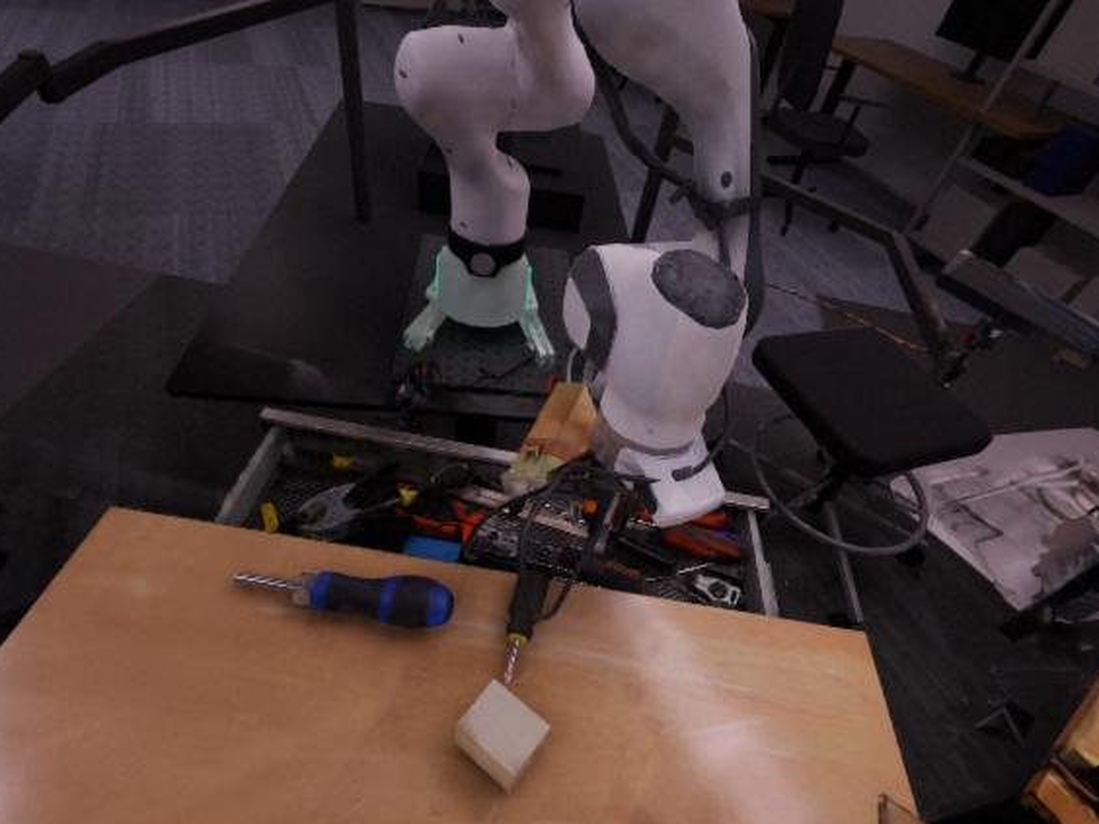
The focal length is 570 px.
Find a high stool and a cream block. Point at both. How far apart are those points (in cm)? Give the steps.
High stool: at (850, 369), depth ≈ 146.4 cm
Cream block: at (495, 745), depth ≈ 39.1 cm
Difference across the image ≈ 89.2 cm
Depth difference = 146.4 - 39.1 = 107.3 cm
Total distance = √(difference across the image² + depth difference²) = √(89.2² + 107.3²) = 139.5 cm
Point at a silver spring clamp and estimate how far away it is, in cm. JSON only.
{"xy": [336, 509], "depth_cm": 64.1}
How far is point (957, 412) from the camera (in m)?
1.406
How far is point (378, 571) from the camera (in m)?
0.512
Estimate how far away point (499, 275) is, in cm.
86.5
